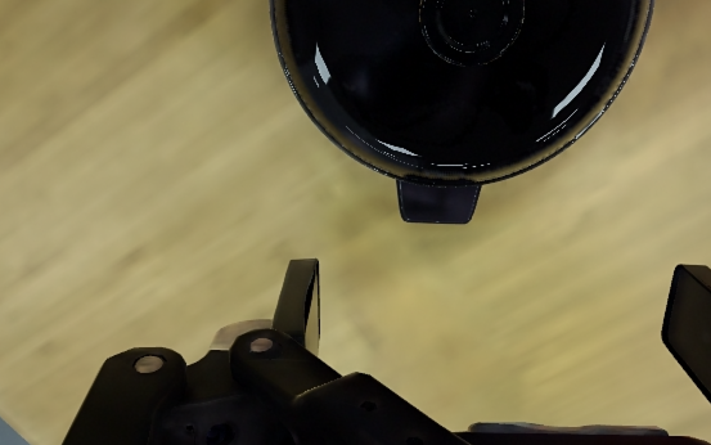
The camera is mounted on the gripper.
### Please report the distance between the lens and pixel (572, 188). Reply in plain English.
Pixel (572, 188) is at a depth of 0.298 m.

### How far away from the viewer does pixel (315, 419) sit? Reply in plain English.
The distance between the lens and pixel (315, 419) is 0.089 m.

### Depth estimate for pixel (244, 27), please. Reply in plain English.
From the lens, pixel (244, 27) is about 0.274 m away.

